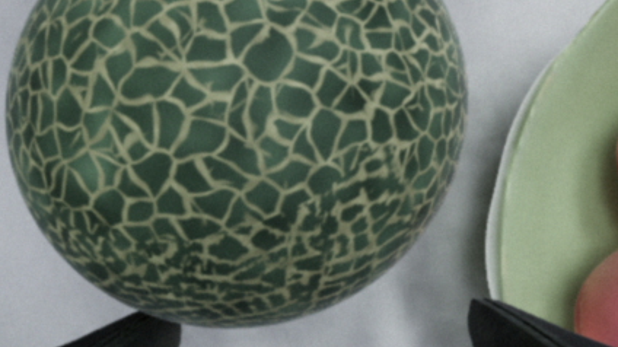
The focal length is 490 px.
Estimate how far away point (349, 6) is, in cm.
9.2
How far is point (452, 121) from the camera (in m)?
0.11
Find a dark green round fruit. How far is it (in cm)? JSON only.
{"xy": [233, 82], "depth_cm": 8.5}
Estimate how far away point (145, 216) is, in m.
0.09
